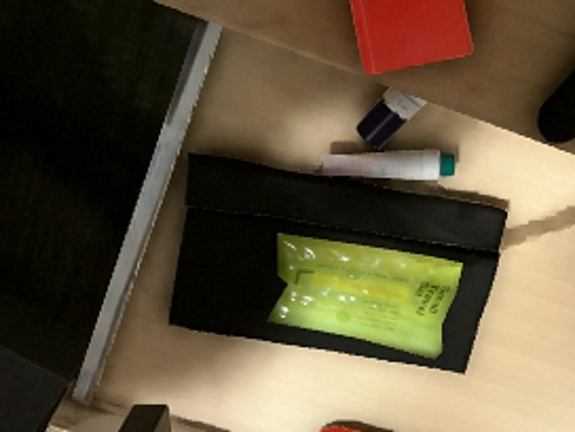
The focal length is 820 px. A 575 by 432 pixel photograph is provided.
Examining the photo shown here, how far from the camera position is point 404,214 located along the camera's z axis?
16.87 inches

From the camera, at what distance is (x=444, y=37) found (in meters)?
0.30

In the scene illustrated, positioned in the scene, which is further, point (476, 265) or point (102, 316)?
point (102, 316)

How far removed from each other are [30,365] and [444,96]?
0.88 m

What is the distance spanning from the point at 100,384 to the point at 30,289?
81.2 cm

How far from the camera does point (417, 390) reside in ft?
1.62

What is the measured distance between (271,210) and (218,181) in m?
0.03

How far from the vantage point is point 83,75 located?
112.9 centimetres

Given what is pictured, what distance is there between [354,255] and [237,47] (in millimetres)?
123

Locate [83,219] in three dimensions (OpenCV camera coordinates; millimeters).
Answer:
(-281, 2, 1221)

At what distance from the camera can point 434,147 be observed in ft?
1.40

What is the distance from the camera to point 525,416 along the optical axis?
496 mm

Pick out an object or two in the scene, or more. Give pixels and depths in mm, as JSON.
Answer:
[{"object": "black pouch", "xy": [237, 286], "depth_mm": 458}, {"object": "white tube", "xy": [398, 162], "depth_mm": 415}, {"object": "green packet", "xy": [320, 299], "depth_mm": 453}]

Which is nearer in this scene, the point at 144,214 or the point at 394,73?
the point at 394,73

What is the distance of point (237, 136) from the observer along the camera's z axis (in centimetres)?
43.3

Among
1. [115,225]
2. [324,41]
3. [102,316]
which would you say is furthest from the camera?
[115,225]

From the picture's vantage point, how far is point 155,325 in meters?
0.49

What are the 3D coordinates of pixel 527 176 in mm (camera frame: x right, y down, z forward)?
(129, -21, 429)
